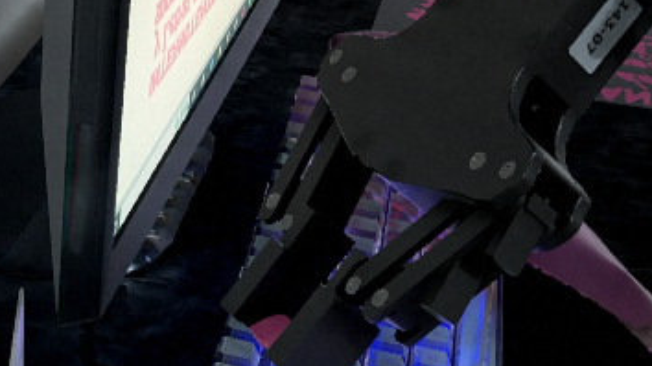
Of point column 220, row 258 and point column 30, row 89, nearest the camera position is point column 220, row 258.
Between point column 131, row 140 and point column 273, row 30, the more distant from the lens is point column 273, row 30.
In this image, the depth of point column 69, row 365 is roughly 67 cm.
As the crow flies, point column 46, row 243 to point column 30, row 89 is 17 cm.
